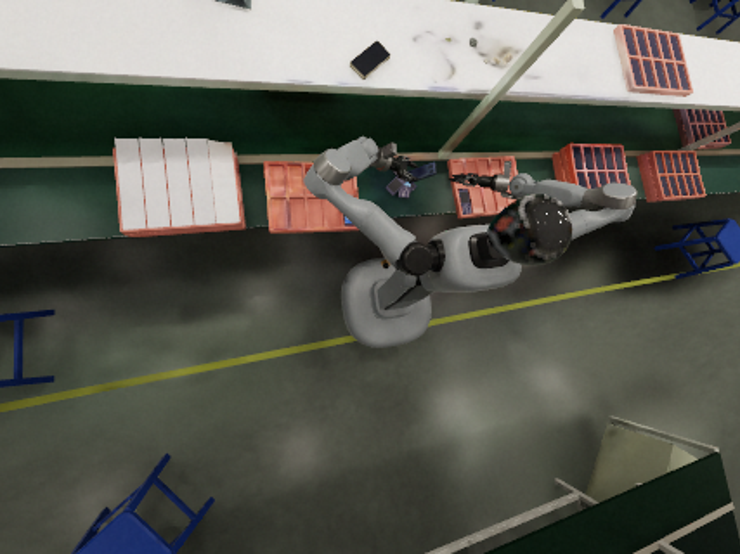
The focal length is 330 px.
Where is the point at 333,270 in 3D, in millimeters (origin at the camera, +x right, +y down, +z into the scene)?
(-239, -41, 2233)

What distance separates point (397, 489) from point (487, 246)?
6.353ft

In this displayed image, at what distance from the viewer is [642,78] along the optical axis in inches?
54.99

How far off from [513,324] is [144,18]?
2.578 meters

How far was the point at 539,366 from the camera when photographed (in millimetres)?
2489

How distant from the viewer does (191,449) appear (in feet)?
6.319

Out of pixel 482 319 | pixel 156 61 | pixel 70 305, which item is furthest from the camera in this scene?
pixel 482 319

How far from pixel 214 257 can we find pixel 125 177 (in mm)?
885

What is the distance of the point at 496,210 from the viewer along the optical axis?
169.6 centimetres

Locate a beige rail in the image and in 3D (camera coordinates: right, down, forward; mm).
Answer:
[61,163], at (-1152, -426, 1309)

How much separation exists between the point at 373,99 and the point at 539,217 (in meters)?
1.262

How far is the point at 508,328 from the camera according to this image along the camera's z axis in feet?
8.109

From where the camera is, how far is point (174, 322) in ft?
6.532

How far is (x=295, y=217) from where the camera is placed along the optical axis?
1458 mm

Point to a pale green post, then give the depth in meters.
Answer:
(473, 118), 1.340 meters

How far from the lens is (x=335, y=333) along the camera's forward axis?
2.182 m

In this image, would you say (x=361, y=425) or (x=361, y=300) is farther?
(x=361, y=425)

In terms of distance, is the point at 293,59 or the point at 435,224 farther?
the point at 435,224

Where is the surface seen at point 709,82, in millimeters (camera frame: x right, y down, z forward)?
(1731, -993, 1546)

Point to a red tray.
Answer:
[162, 172]

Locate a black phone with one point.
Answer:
(366, 64)
